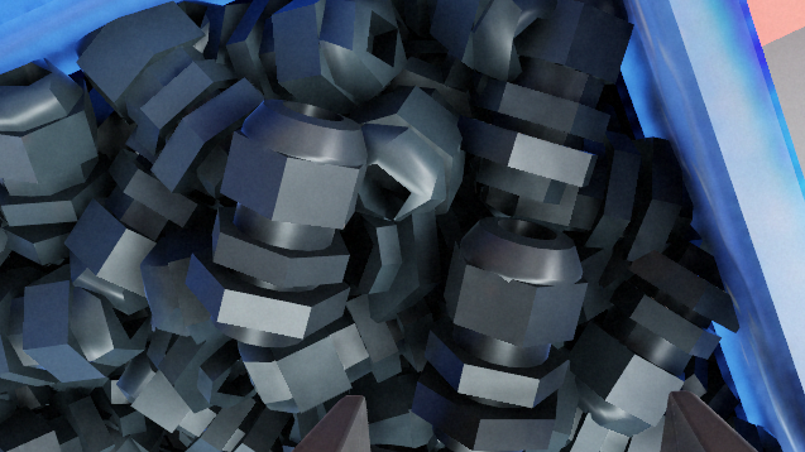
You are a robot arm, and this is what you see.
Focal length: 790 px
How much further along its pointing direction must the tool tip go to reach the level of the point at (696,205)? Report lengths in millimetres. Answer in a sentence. Measured along the approach axis, the fingertips are short of the point at (696,205) by 29 millimeters.
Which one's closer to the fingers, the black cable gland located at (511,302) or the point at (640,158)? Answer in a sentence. Of the black cable gland located at (511,302) and the point at (640,158), the one with less distance to the fingertips is the black cable gland located at (511,302).
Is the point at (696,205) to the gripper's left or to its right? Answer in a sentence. Relative to the gripper, the point at (696,205) is on the right.
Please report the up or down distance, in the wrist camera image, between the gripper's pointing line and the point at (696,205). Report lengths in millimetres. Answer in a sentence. From the hand camera's perspective, the point at (696,205) is offset from the gripper centerline by 21 millimeters up.
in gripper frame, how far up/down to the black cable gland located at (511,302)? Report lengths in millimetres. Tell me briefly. You'd move 18 millimeters up.
